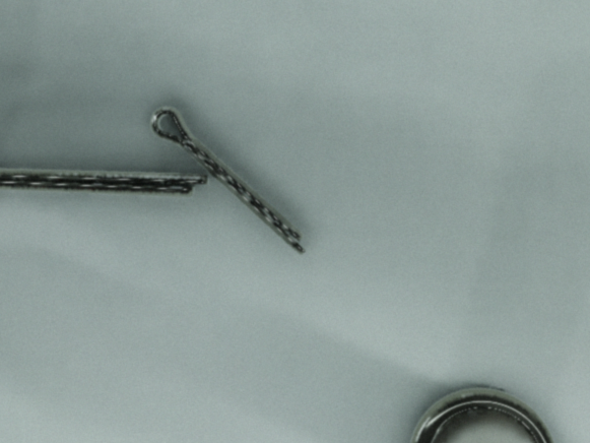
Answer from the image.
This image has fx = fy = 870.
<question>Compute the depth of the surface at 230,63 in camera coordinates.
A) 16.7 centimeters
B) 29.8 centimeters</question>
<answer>A</answer>
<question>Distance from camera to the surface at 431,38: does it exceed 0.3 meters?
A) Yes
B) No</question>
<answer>B</answer>
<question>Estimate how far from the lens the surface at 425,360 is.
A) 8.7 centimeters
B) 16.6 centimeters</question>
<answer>B</answer>
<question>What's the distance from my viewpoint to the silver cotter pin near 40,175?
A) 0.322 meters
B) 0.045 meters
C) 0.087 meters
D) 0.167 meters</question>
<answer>D</answer>
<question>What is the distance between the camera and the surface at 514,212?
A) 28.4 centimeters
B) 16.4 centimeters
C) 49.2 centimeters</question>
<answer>B</answer>
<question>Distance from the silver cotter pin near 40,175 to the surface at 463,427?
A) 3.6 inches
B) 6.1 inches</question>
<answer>A</answer>
